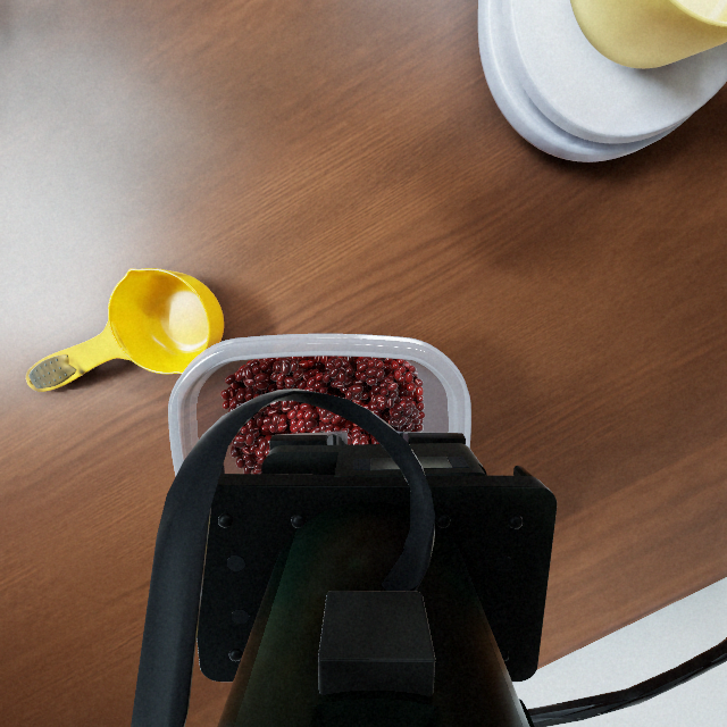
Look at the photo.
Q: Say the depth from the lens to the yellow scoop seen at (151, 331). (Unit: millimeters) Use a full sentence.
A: The yellow scoop seen at (151, 331) is at a depth of 224 millimeters.
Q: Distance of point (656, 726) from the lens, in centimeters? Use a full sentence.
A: In this image, the depth of point (656, 726) is roughly 25.3 centimeters.
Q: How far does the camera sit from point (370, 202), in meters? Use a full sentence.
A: In this image, the depth of point (370, 202) is roughly 0.217 meters.
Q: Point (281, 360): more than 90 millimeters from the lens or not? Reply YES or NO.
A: YES
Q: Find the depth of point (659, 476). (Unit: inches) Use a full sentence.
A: Point (659, 476) is at a depth of 10.9 inches.
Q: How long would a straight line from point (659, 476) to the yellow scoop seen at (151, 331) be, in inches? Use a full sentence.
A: Measured point to point, point (659, 476) and the yellow scoop seen at (151, 331) are 16.7 inches apart.
